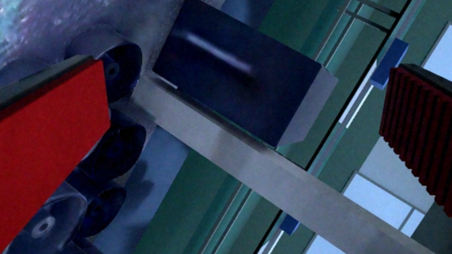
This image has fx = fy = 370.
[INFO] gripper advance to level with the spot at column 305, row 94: 350 millimetres
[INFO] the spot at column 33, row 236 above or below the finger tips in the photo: below
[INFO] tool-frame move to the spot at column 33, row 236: 200 millimetres to the left; 195 millimetres down; 167 millimetres forward
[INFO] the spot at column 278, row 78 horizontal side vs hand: right
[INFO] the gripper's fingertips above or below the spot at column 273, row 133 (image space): above
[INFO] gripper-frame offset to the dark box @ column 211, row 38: 47 millimetres to the left; 53 millimetres down; 425 millimetres forward
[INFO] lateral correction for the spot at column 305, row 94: 81 millimetres to the right
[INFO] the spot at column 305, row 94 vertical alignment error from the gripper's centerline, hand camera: 115 millimetres down
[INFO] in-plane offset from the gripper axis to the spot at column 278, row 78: 46 millimetres to the right; 97 millimetres down
